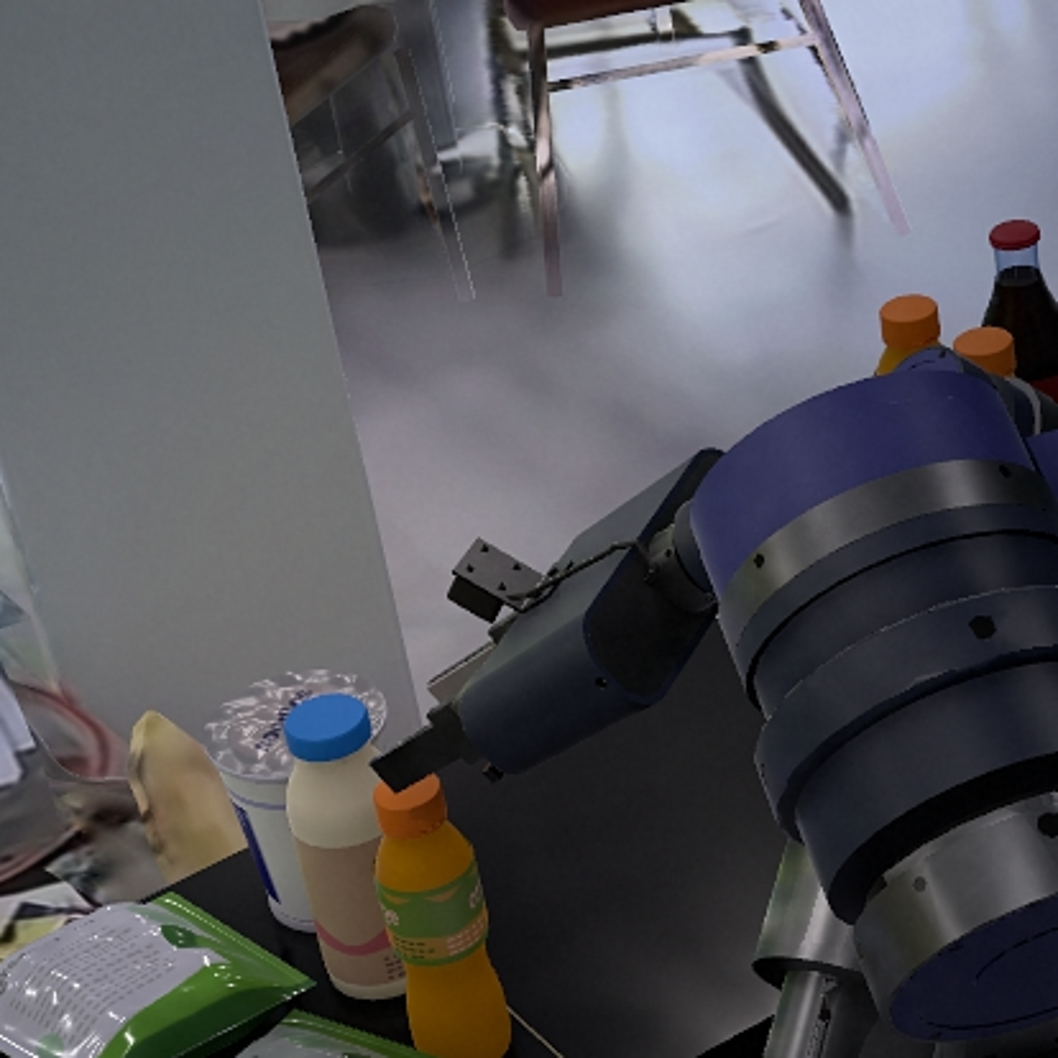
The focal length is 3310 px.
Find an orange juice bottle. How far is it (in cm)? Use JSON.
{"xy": [445, 913], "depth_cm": 153.6}
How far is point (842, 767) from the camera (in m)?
0.85
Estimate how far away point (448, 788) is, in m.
1.80
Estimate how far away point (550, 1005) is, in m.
1.63
